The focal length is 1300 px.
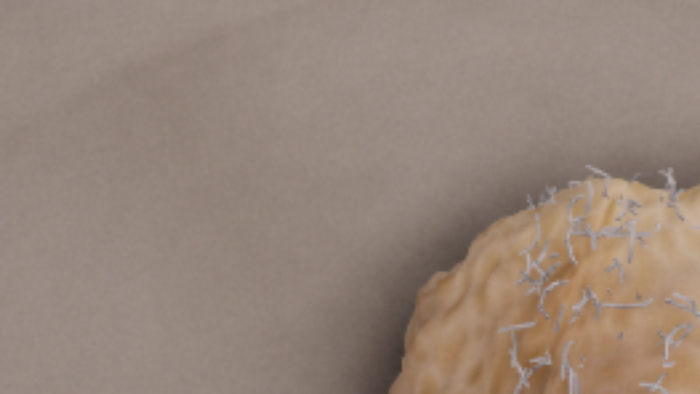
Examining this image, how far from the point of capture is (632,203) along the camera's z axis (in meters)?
0.120

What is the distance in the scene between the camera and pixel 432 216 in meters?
0.149

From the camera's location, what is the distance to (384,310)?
146mm

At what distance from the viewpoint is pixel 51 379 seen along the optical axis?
0.148m

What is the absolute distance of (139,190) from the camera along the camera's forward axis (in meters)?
0.155

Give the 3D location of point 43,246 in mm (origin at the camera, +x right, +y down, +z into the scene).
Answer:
(-34, 5, 154)

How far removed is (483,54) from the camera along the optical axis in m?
0.156

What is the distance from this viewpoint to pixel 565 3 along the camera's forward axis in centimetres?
15.7

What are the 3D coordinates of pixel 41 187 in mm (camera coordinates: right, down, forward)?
(-35, -1, 157)

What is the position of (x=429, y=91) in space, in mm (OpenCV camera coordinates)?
(9, -13, 155)

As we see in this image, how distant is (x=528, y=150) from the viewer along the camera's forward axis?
0.151 meters

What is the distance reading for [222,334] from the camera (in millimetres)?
148
